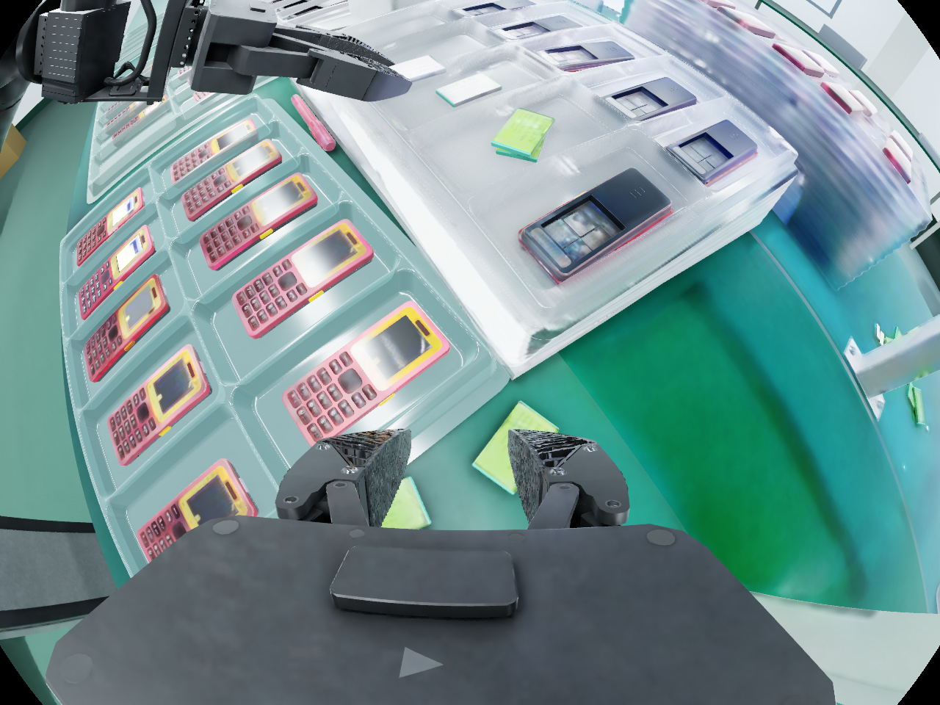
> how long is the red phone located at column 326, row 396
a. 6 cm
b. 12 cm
b.
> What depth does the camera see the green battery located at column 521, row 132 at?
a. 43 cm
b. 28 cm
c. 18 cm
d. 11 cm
b.
